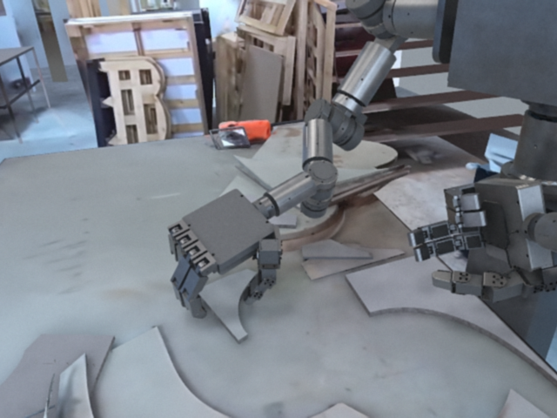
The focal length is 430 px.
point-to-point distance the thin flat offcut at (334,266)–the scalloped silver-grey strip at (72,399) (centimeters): 53.9
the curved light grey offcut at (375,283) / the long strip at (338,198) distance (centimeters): 28.8
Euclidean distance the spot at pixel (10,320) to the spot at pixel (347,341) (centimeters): 63.7
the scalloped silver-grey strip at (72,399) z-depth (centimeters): 60.0
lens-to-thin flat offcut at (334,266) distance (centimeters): 90.8
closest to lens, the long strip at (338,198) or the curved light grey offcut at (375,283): curved light grey offcut
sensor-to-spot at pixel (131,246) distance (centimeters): 101.7
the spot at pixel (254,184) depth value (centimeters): 119.5
